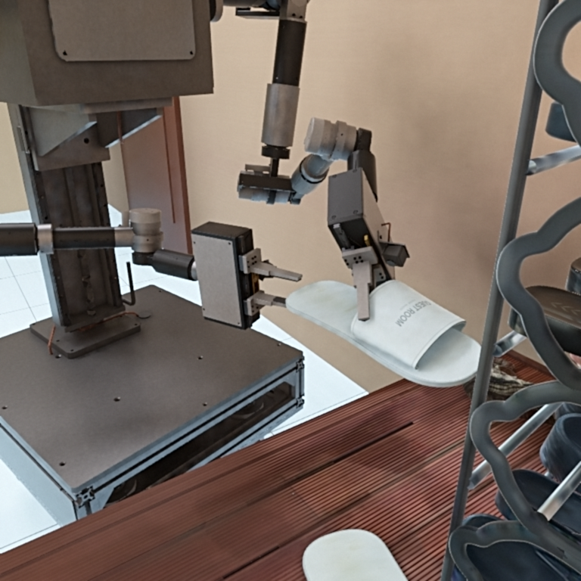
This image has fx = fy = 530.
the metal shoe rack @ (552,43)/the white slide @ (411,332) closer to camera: the metal shoe rack
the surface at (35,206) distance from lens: 97.4 cm
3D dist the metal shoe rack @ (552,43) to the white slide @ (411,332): 34.0 cm
